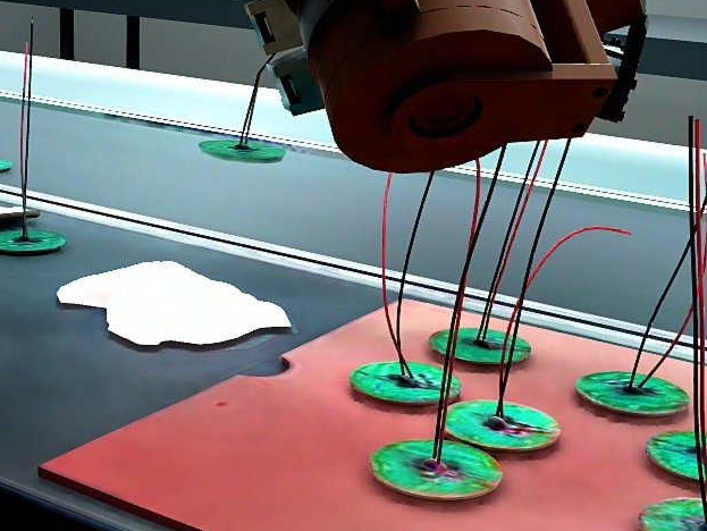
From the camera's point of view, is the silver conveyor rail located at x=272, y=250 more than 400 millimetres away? Yes
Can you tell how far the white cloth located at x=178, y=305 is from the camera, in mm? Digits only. 709
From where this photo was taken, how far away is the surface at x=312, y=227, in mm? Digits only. 989
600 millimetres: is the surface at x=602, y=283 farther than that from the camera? Yes
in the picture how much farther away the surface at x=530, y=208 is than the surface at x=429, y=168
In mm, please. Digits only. 698
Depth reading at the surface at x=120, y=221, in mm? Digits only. 943
